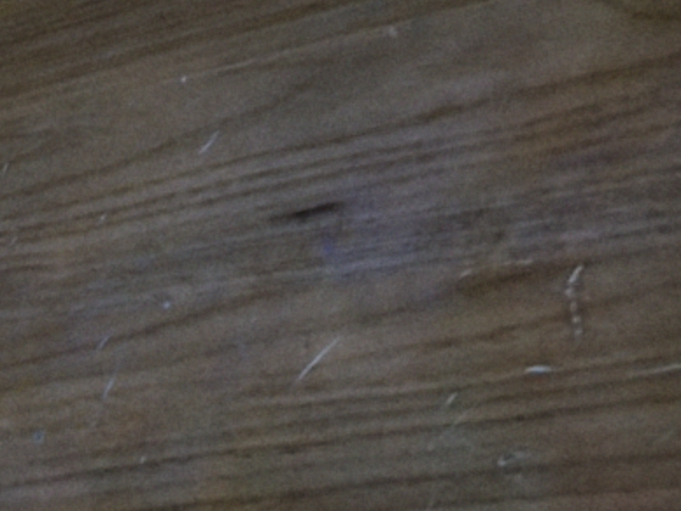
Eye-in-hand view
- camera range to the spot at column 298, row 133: 17 inches
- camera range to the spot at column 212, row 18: 18 inches
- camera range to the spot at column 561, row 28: 16 inches
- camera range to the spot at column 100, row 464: 16 inches
